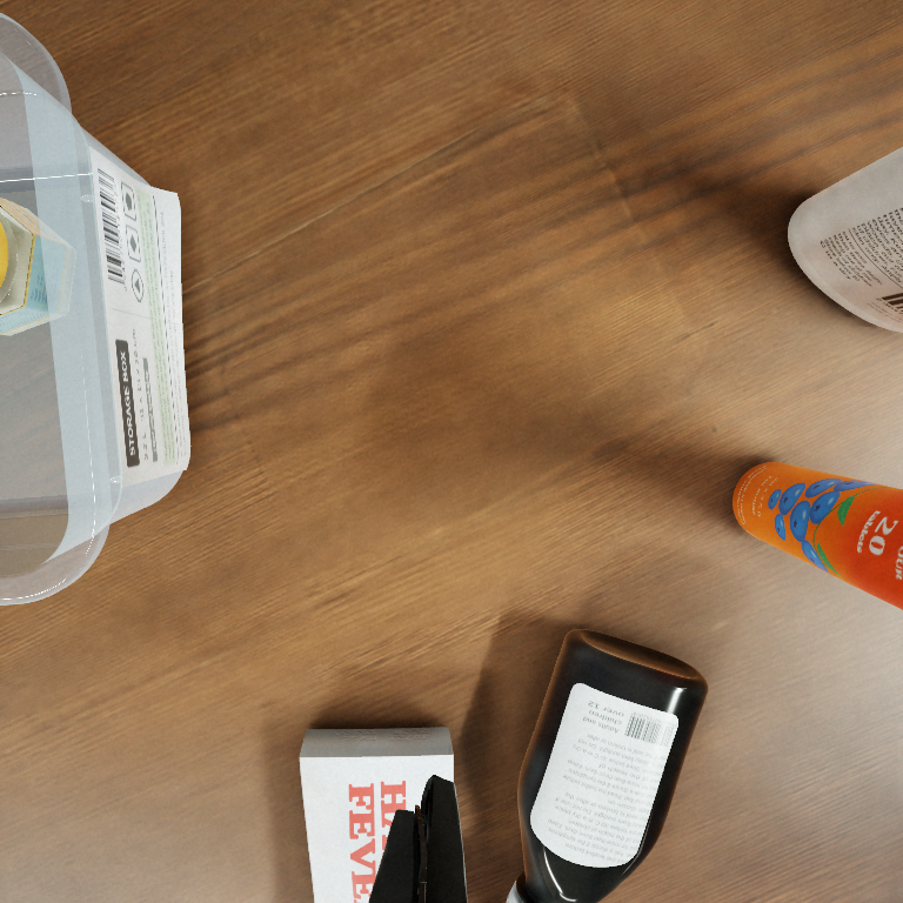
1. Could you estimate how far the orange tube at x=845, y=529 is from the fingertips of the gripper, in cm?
About 13.3 centimeters straight-line.
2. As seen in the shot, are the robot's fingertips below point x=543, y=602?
Yes.
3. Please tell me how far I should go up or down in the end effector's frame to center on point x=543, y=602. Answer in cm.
Move the gripper 8.1 centimeters down.
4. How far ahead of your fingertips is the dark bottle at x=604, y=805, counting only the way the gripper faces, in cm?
Roughly 8.5 centimeters ahead of the tips.
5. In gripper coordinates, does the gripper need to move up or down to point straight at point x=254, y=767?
Go down.
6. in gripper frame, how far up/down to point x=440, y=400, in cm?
Move 1.7 centimeters down.
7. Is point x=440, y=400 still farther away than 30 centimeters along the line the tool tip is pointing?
No.
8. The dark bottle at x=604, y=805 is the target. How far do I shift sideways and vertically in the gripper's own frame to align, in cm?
It's 5.3 centimeters right and 11.6 centimeters down.
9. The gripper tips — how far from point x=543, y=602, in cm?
16.6 centimeters from the fingertips.
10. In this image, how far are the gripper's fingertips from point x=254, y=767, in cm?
I'd put it at 19.1 centimeters.
